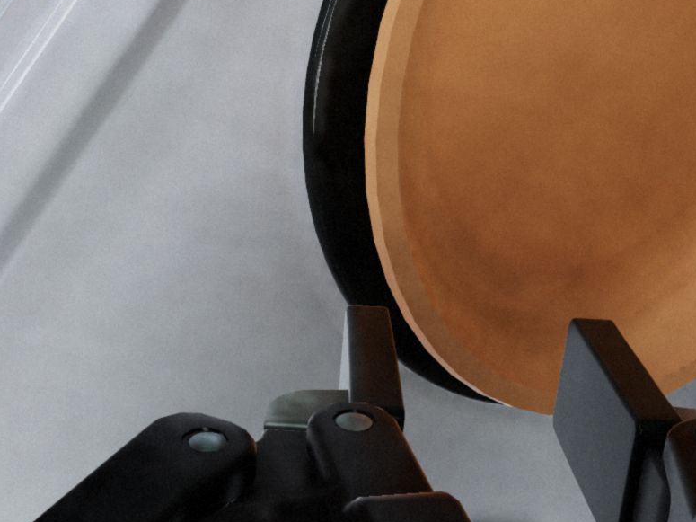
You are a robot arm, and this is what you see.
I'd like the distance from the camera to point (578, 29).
around 26.1 cm
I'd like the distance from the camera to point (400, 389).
around 14.0 cm
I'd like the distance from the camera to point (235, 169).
around 25.1 cm
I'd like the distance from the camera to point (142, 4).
around 22.1 cm
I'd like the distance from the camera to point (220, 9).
around 23.7 cm
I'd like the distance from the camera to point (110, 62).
around 22.2 cm
